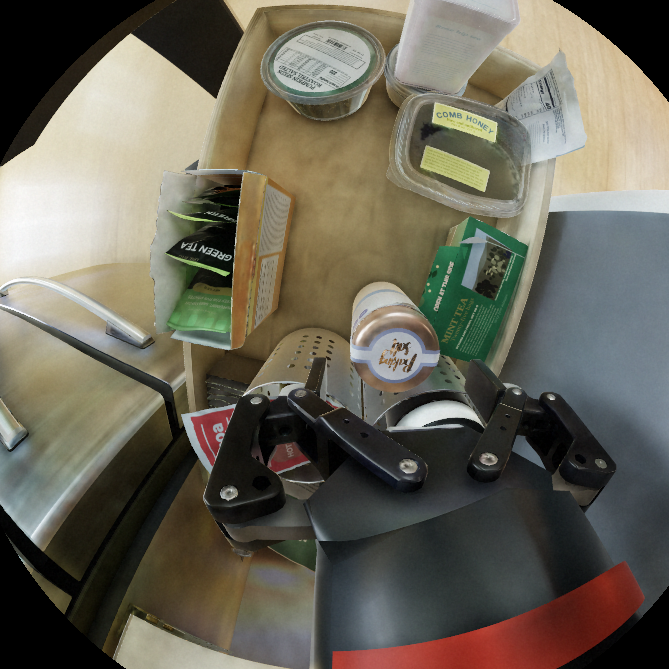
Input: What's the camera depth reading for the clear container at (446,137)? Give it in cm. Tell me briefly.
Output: 19.3 cm or so.
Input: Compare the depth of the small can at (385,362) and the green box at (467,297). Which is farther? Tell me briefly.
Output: Looks like the green box.
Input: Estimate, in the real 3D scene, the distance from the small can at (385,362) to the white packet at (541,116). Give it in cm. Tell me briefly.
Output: That's roughly 28.7 cm.
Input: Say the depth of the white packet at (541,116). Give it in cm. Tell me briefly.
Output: 14.9 cm.
